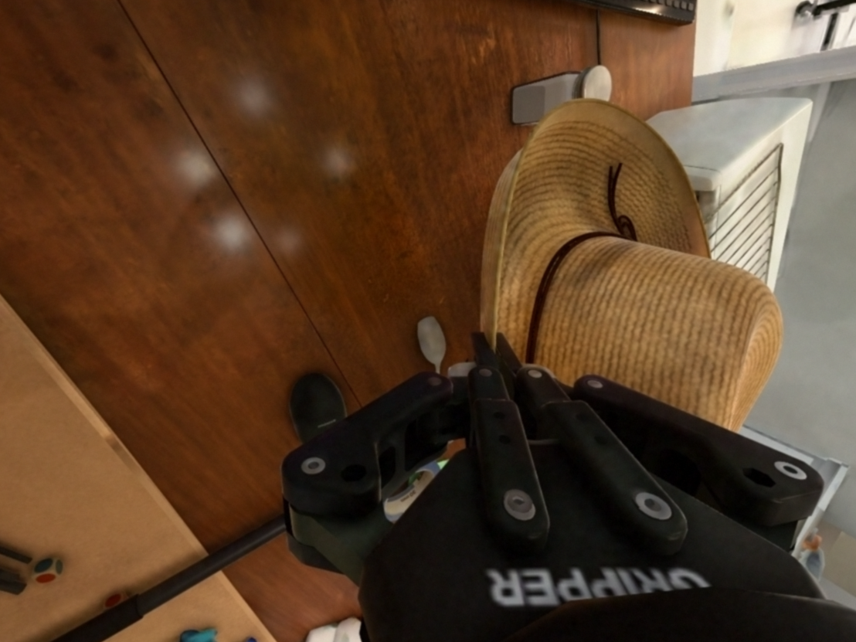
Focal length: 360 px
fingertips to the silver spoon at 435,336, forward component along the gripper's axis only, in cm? about 28.1 cm
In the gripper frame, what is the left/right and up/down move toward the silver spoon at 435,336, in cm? 0.8 cm left, 11.5 cm down
